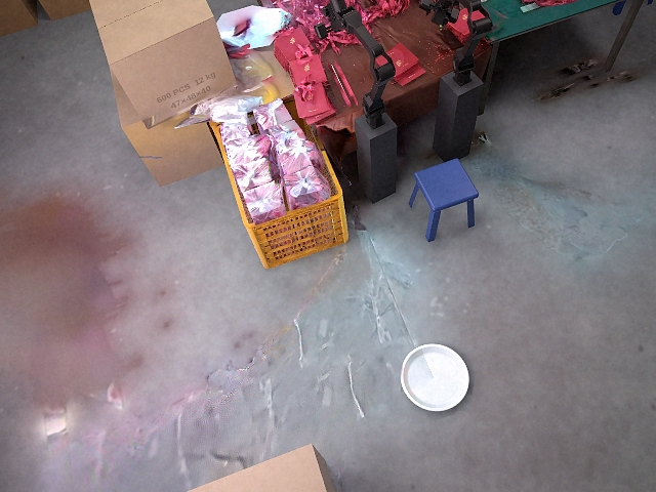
Tell me the distance between the stool at column 443, row 185 and the round white dish at column 422, row 381. Don't use digits. Answer: ninety centimetres
Tell me the distance between pixel column 442, row 90 and pixel column 399, row 110. Don't use digits. Answer: twenty-two centimetres
Tell me the distance between pixel column 223, row 137 and pixel column 291, row 42. Don't use digits. Answer: fifty-six centimetres
Tell me the distance between pixel column 376, row 406 and pixel column 438, row 97. Don't use digits. Answer: one hundred forty-seven centimetres
Could you check if the stool at column 443, row 185 is closer to the camera than 600 centimetres? Write 1 for yes and 0 for no. Answer: 1
What's the z-distance of the round white dish at column 422, row 381 from the camera? Don't use digits. Answer: two hundred thirty-five centimetres
How far off is pixel column 399, row 110 from whoever took this picture? Don't use digits. Answer: two hundred fifty-five centimetres
